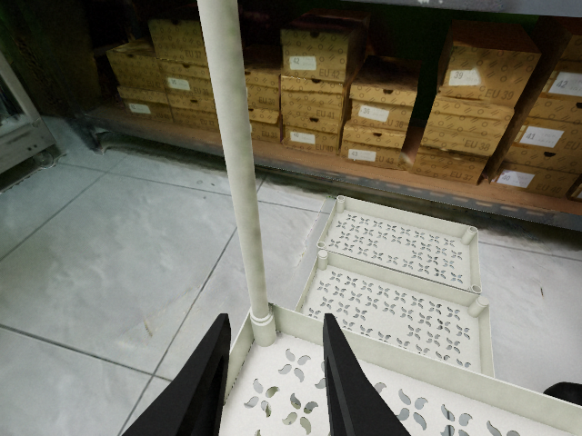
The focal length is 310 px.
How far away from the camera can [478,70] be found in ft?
1.978

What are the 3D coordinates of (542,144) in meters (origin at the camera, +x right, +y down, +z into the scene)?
(0.535, -0.156, 0.652)

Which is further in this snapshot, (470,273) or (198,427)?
(470,273)

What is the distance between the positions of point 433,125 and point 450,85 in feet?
0.281

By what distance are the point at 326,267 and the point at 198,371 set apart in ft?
2.029

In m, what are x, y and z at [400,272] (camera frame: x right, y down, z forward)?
(0.231, 0.114, 0.646)

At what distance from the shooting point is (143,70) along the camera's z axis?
903mm

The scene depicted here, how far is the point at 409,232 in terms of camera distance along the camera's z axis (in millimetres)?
783

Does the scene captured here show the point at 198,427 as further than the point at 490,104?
No

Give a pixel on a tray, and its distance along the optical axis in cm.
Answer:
[478, 361], 55.3 cm

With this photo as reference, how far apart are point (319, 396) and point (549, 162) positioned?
72.9cm

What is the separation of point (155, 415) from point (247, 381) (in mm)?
221

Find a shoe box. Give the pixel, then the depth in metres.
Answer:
[127, 62], 0.901 metres

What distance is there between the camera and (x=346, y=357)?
0.313 ft

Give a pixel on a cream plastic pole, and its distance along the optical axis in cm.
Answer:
(238, 140), 15.0 cm

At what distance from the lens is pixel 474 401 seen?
0.862 feet

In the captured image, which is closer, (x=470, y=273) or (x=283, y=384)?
(x=283, y=384)

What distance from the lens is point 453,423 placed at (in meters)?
0.251

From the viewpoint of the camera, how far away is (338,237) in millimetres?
772

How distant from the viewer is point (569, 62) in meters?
0.550
